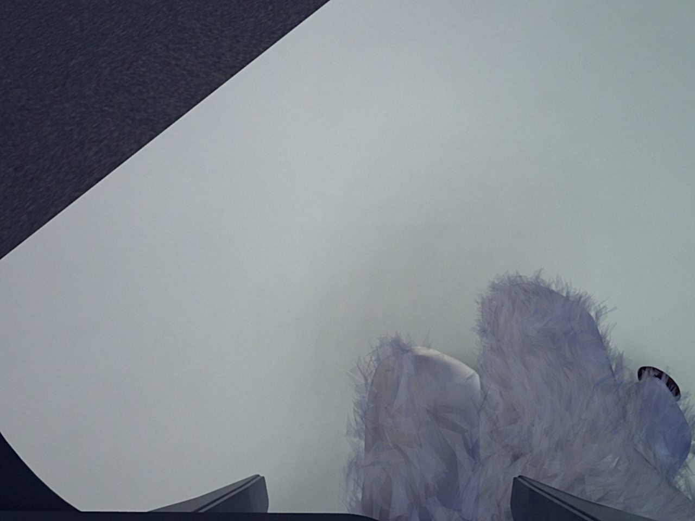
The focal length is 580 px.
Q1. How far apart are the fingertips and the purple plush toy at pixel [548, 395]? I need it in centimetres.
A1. 8.7 centimetres

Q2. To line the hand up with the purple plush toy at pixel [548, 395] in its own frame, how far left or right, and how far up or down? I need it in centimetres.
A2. Right by 6.1 centimetres, then down by 1.8 centimetres

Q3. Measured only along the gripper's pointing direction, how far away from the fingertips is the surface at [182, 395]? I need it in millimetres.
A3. 134 millimetres

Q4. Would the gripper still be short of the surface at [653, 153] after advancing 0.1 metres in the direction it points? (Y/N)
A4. Y

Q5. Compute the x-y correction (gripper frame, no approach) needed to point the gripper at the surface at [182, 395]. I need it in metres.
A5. Left by 0.110 metres, then down by 0.094 metres

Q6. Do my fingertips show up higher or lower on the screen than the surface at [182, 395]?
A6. Lower

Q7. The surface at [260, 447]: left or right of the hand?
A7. Left

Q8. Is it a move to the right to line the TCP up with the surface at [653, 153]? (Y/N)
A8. Y

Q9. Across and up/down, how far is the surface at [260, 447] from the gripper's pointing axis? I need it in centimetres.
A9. Left by 6.2 centimetres, then down by 10.5 centimetres

